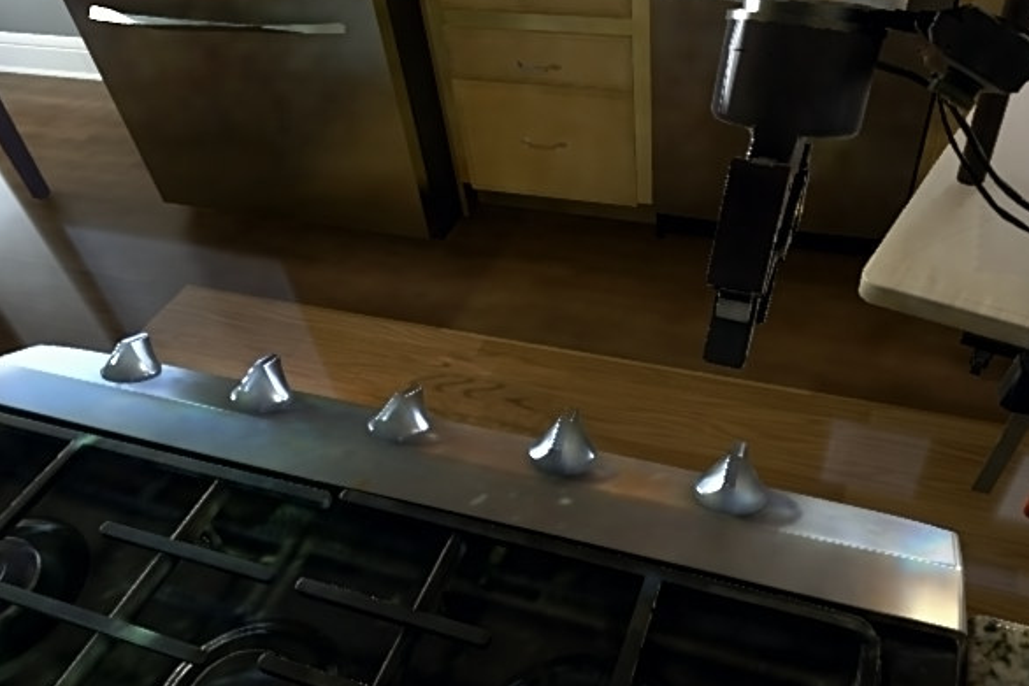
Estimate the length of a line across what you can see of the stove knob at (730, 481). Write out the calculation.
Physical span ≈ 4.1 cm
Edges: (697, 497), (755, 471)
Apparent span = √((755 - 697)² + (497 - 471)²) = 64 px
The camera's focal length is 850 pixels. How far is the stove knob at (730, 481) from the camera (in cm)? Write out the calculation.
Distance from the camera = focal length · physical span / apparent span = 850 · 4.1 / 64 = 54.5 cm
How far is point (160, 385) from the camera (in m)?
0.68
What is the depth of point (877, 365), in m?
1.89
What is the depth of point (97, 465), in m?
0.65
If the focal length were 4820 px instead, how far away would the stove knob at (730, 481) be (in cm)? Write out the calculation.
Distance from the camera = focal length · physical span / apparent span = 4820 · 4.1 / 64 = 308.8 cm
